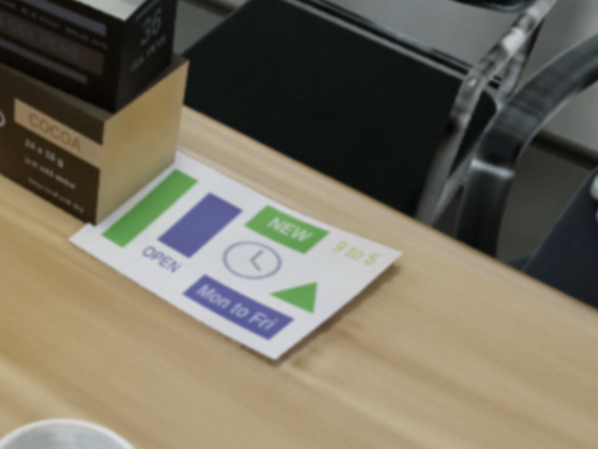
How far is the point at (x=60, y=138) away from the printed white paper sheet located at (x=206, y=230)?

Roughly 0.4 ft in a straight line.

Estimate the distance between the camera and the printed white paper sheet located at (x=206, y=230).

I'd say 3.1 ft.

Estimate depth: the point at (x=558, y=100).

Looks like 4.6 ft.

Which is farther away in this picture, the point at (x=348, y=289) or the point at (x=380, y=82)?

It's the point at (x=380, y=82).

